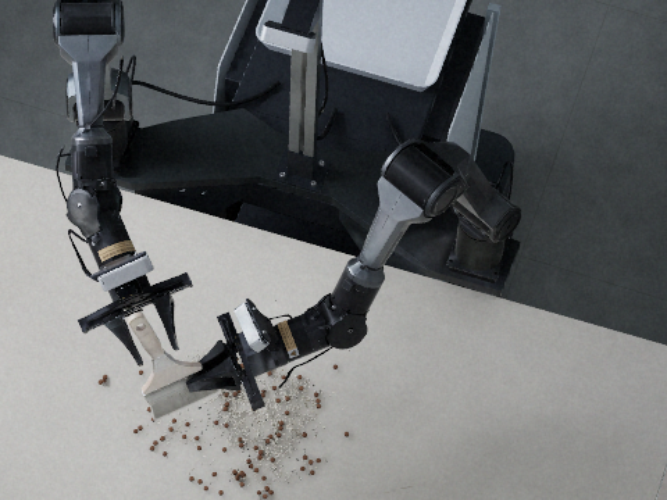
- Tell me if the paint brush at pixel (168, 370) is beyond 3 m from the camera. True or false?
= true
- Based on this photo, what's the distance between the paint brush at pixel (168, 370) and the point at (485, 240) in m? No need to be exact.
= 0.5
- Give me the direct distance from the point at (406, 20) to the point at (334, 485). Report lengths in m. No need to be exact.
= 0.8
- I'd like the distance from the camera to the point at (320, 415). Report lengths in m. No need to be exact.
= 3.9
- What's the depth of the point at (485, 240) in this frame in m? No need to be exact.
= 3.9
- What's the camera depth reading for the point at (228, 402) in m? No need to be exact.
= 3.9
